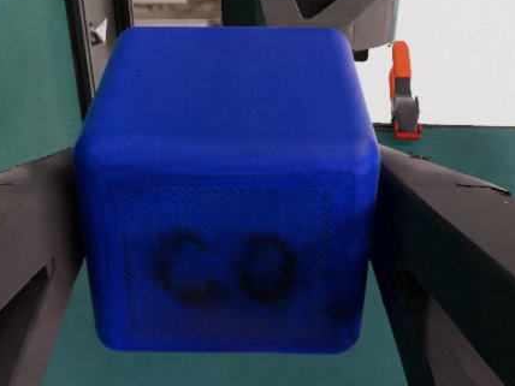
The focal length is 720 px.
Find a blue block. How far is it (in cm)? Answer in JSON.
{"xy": [225, 245], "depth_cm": 9.7}
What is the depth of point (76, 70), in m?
0.634
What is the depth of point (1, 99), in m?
0.480
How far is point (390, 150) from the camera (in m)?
0.111
